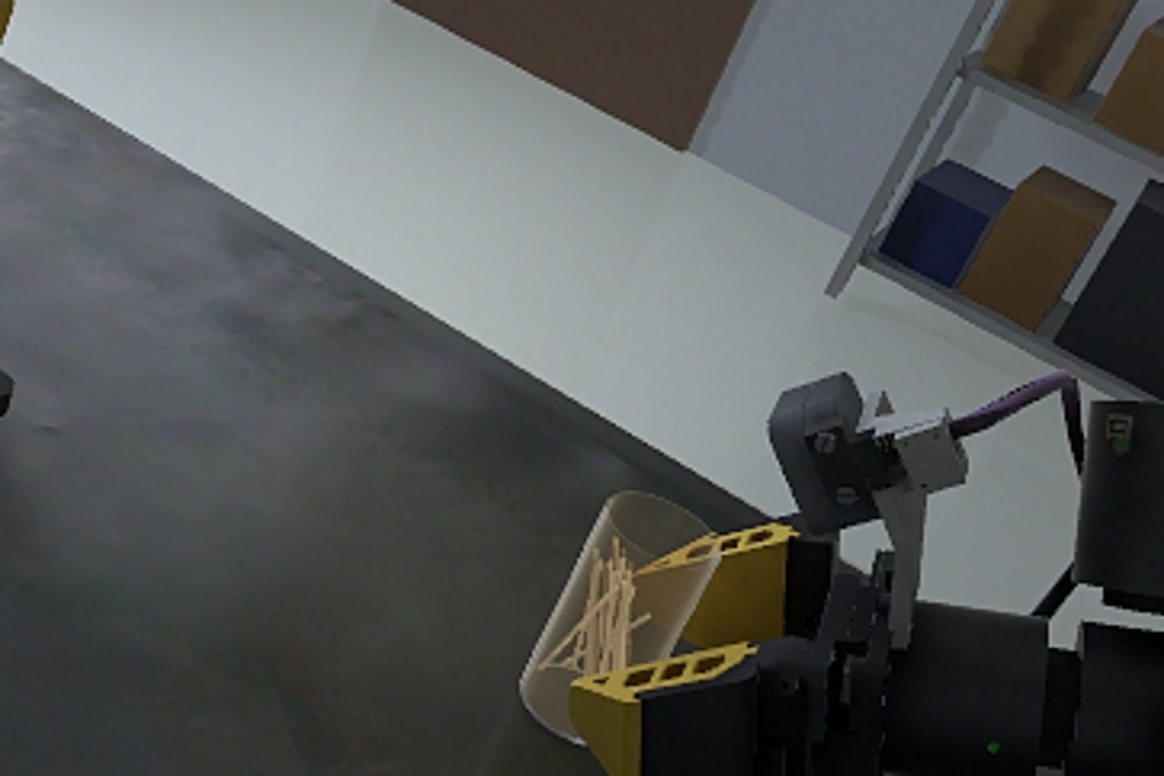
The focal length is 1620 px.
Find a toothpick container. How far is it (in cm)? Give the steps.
Pixel: (652, 543)
Edge pixels: (561, 735), (676, 505)
Span in the image = sqrt((676 - 561)^2 + (735 - 505)^2) = 257 px
Real span: about 8.8 cm
Depth = focal length * real span / span in the image = 1620 * 8.8 / 257 = 55.5 cm
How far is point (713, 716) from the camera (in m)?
0.48
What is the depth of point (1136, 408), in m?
0.49
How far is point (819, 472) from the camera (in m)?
0.49
